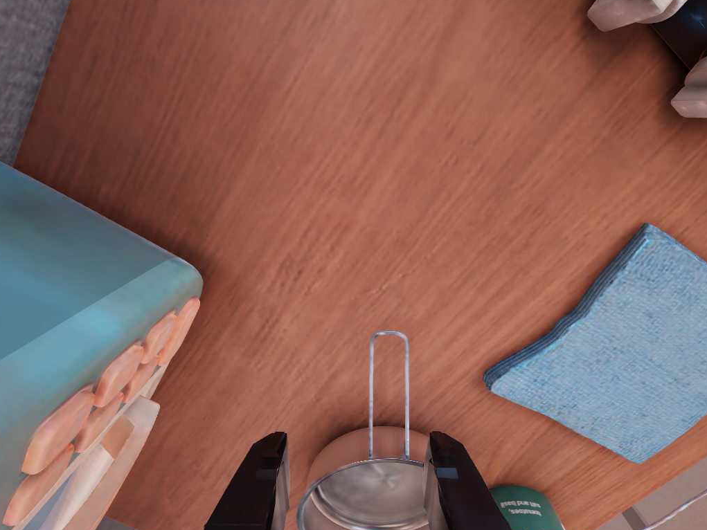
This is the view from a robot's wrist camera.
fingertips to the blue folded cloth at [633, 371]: 152 millimeters
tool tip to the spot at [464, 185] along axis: 68 millimeters
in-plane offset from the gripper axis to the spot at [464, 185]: right 48 millimeters, then up 83 millimeters
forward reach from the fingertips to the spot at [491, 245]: 67 millimeters
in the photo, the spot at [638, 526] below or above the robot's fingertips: below
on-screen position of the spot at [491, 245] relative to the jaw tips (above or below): above
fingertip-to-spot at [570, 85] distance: 164 millimeters
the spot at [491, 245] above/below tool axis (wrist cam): up 56 millimeters
